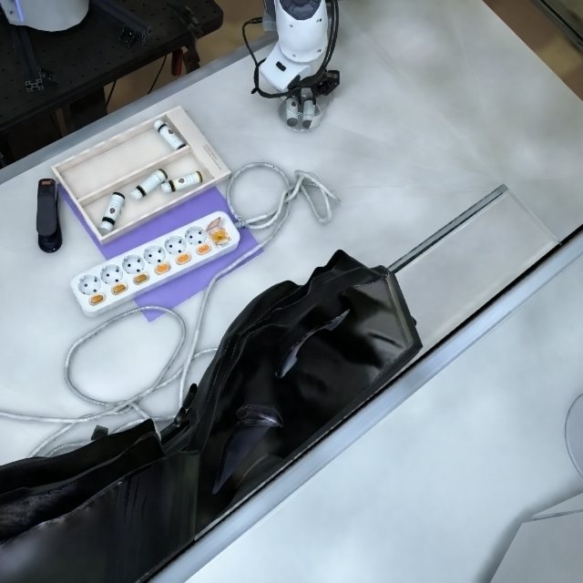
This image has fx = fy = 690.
In this picture, how far from the camera is the white power strip at <98, 295>?
A) 2.7 meters
B) 0.8 meters
C) 1.2 meters
D) 1.8 meters
C) 1.2 meters
What distance separates the bottle at <114, 211> from the camera?
A) 1.3 meters
B) 2.1 meters
C) 0.5 meters
D) 0.8 meters
A) 1.3 meters
Does the camera see the coiled white cable at <224, 271> at a greater distance than the black bag at <271, 379>?
A) Yes
B) No
A) Yes
